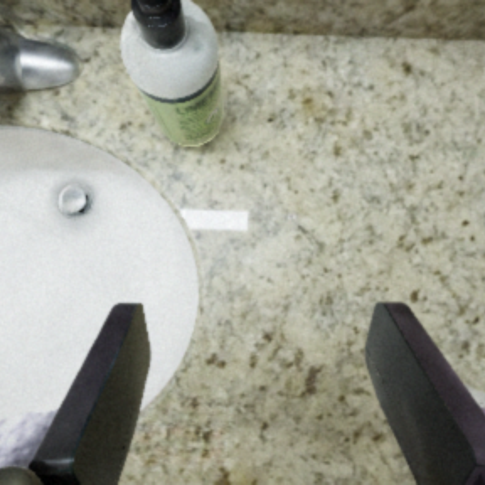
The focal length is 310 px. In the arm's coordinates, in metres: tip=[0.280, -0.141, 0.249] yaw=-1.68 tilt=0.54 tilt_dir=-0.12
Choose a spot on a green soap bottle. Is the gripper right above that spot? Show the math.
Green soap bottle: pixel (199, 113)
Spot straight below the gripper: (241, 273)
Offset right in the picture ≈ -0.036 m
Offset up in the picture ≈ 0.132 m
Picture right, in the arm's axes = (cos(yaw), sin(yaw)) = (cos(-1.68), sin(-1.68)) = (-0.109, -0.994)
Picture up, in the arm's axes = (-sin(yaw), cos(yaw)) = (0.994, -0.109)
Move = offset right * picture right + offset up * picture up = -0.036 * (-0.109, -0.994) + 0.132 * (0.994, -0.109) = (0.135, 0.021) m
New position = tip + move = (0.280, -0.141) + (0.135, 0.021) = (0.415, -0.120) m
Length of the move = sqrt(0.135^2 + 0.021^2) = 0.137 m
Lined up (within 0.02 m)? 0.137 >= 0.02, so no
